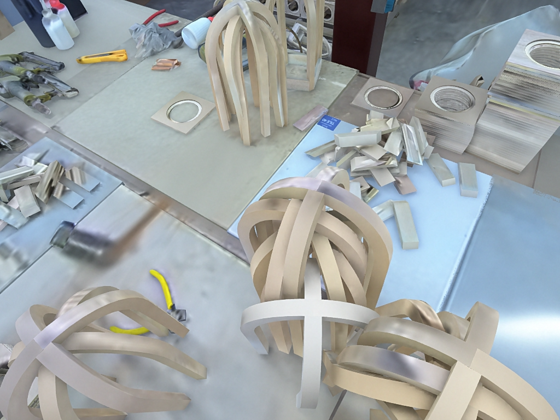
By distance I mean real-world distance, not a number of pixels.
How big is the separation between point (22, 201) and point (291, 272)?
69.0 cm

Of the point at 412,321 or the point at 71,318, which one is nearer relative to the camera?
the point at 412,321

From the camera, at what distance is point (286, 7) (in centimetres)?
225.5

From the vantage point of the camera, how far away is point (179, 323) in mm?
493

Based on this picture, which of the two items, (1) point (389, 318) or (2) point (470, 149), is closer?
(1) point (389, 318)

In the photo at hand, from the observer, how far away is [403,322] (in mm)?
266

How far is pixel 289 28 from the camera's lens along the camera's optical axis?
3.556ft

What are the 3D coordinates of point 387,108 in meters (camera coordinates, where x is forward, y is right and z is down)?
(0.828, 0.270, -0.255)

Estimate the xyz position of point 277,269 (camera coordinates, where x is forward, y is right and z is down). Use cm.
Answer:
(30.7, -0.2, 5.5)

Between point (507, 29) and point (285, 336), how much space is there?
3.309 feet

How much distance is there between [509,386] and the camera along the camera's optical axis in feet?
0.712

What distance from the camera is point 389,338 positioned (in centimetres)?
27.5

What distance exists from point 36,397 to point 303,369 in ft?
1.521

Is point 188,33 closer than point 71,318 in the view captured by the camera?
No

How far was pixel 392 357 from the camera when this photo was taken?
253 millimetres

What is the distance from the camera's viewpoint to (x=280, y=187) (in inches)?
12.66

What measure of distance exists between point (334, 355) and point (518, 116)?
1.862 feet
